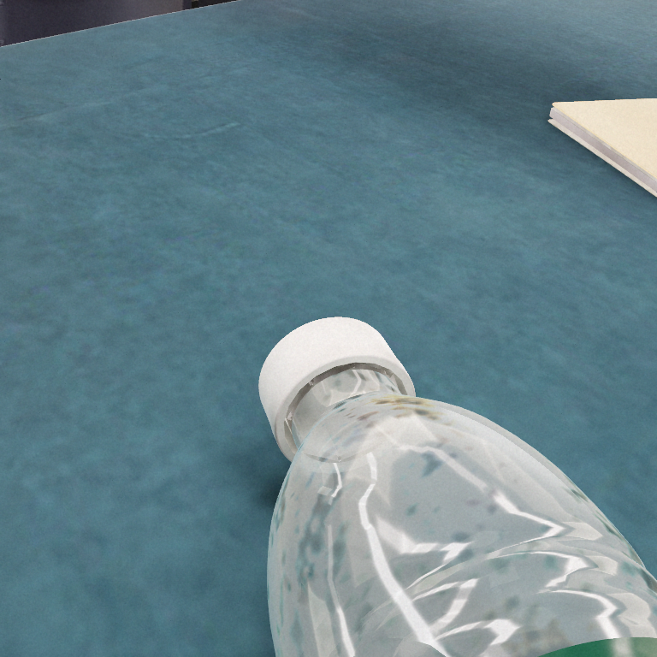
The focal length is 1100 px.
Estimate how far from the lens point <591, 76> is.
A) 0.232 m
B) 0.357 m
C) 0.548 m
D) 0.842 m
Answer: C) 0.548 m
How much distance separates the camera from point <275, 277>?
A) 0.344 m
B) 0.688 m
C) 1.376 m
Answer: A) 0.344 m
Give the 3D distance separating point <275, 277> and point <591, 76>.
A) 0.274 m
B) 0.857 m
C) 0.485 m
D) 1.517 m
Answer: A) 0.274 m
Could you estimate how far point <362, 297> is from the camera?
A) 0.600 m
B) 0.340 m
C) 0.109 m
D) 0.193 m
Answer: B) 0.340 m
